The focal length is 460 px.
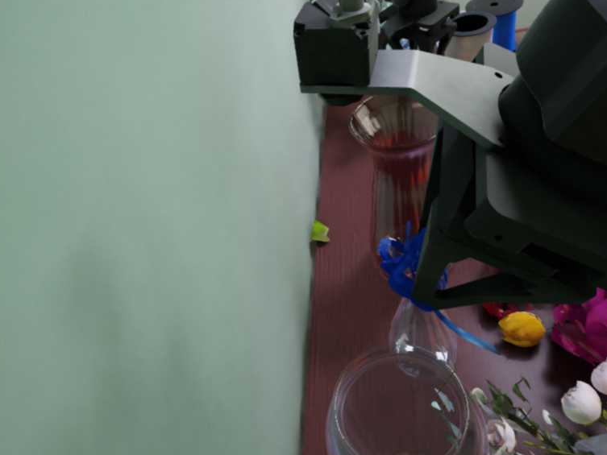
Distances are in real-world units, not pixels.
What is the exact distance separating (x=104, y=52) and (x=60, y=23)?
0.029 m

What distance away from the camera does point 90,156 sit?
20.4 centimetres

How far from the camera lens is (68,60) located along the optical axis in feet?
0.645

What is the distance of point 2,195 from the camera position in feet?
0.512

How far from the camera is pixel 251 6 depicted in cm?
48.5

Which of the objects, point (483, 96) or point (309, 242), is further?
point (309, 242)

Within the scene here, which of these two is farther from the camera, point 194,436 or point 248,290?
point 248,290

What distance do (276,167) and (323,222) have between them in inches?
7.14

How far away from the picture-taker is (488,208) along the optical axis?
14.0 centimetres

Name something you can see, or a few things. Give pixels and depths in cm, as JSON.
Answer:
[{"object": "leaf", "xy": [322, 230], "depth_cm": 66.2}, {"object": "yellow tulip", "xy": [525, 333], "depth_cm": 46.6}]

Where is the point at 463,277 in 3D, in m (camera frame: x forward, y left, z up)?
(0.559, -0.193, -0.060)

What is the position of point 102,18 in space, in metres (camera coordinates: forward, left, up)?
(0.224, 0.097, 0.101)

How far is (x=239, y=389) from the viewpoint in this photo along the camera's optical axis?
0.343 meters

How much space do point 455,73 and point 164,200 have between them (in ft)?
0.554

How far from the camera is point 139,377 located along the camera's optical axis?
222mm

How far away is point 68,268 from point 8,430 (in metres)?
0.060

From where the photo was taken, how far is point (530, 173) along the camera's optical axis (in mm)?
154

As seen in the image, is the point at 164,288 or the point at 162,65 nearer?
the point at 164,288
